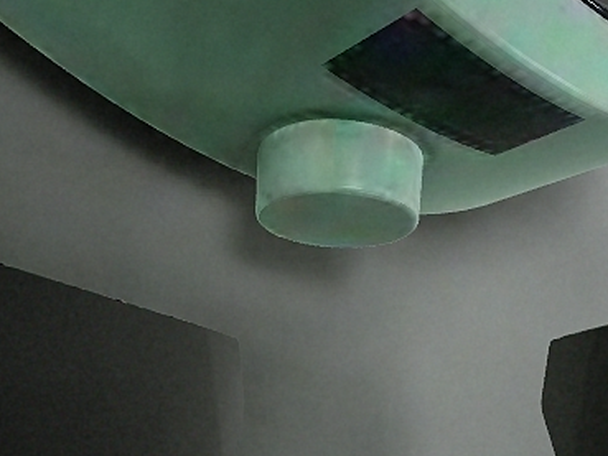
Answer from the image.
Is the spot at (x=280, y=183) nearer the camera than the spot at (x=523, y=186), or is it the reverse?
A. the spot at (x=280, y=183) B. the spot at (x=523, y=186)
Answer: A
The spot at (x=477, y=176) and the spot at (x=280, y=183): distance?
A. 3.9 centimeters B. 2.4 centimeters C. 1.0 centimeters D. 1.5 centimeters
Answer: A
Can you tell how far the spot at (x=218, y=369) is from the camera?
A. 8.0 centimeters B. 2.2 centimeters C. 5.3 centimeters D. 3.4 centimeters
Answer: A
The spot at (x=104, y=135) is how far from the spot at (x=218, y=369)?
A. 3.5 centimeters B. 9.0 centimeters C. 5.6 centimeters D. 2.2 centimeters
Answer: C
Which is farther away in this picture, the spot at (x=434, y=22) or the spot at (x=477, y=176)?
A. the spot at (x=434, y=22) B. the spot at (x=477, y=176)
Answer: B
